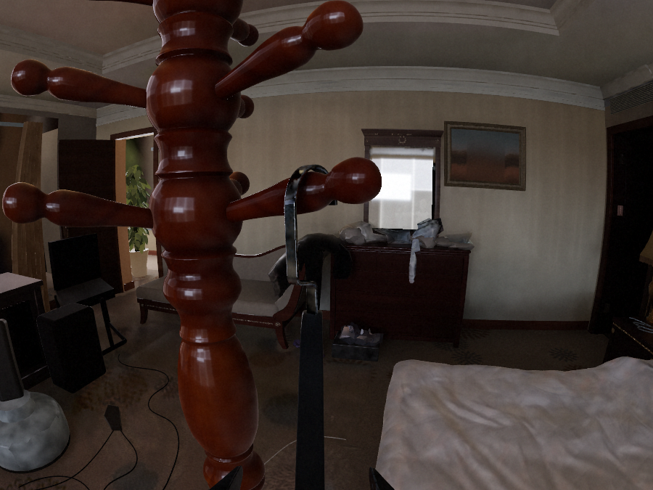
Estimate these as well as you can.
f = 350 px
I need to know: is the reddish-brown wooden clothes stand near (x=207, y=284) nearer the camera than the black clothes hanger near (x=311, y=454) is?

no

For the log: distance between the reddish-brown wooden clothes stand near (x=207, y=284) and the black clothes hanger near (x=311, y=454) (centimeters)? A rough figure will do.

15 cm

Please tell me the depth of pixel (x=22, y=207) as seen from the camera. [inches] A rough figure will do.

6 in

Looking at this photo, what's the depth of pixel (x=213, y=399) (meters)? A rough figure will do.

0.26 m

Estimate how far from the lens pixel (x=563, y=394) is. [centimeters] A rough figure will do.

110 cm

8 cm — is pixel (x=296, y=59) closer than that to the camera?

no

